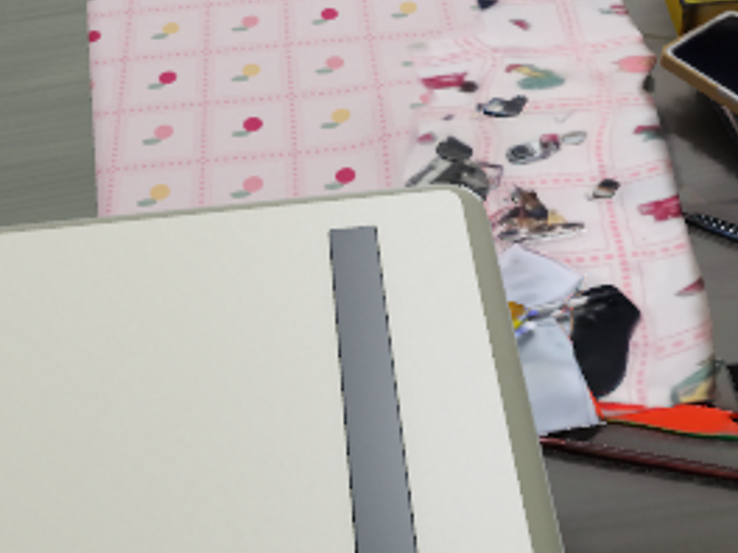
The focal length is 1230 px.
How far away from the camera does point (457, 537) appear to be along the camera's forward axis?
1.674 ft

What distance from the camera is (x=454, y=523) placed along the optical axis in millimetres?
515

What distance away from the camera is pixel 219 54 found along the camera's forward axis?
3.313ft

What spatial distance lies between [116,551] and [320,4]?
64.1 cm

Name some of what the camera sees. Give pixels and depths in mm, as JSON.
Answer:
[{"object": "pink patterned cloth", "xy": [403, 43], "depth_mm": 1009}]

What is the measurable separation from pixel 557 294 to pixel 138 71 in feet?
1.343

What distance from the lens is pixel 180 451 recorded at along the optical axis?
54.5cm

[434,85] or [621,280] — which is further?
[434,85]

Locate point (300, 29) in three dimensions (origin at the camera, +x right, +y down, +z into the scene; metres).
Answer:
(-0.058, -0.209, 1.027)

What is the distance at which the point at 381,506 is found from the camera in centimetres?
52.0

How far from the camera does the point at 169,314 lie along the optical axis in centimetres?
59.8

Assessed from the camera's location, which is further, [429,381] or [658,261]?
[658,261]

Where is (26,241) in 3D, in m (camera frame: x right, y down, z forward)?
(-0.177, -0.018, 0.637)

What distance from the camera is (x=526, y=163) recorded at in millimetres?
898

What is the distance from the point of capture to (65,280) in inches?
24.28

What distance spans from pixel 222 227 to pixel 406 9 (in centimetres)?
46.5

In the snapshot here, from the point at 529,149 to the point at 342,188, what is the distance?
5.54 inches

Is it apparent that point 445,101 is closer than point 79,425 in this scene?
No
